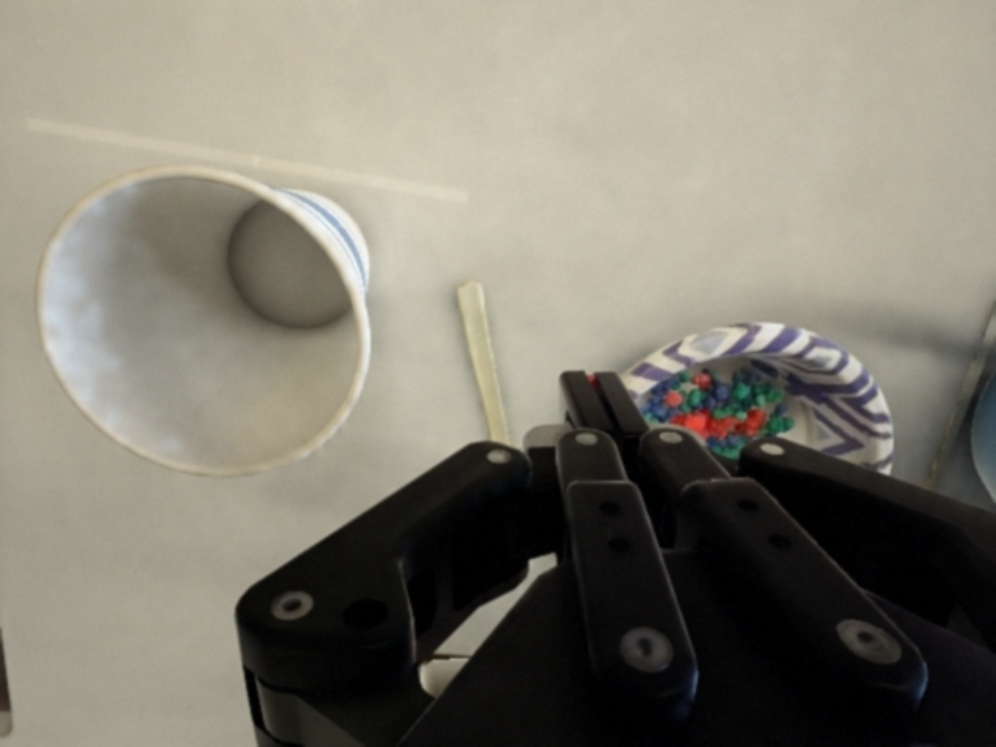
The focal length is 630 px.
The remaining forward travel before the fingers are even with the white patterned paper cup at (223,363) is 7.1 centimeters.
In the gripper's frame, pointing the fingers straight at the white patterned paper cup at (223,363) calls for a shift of 12.2 centimeters to the left and 1.3 centimeters down.
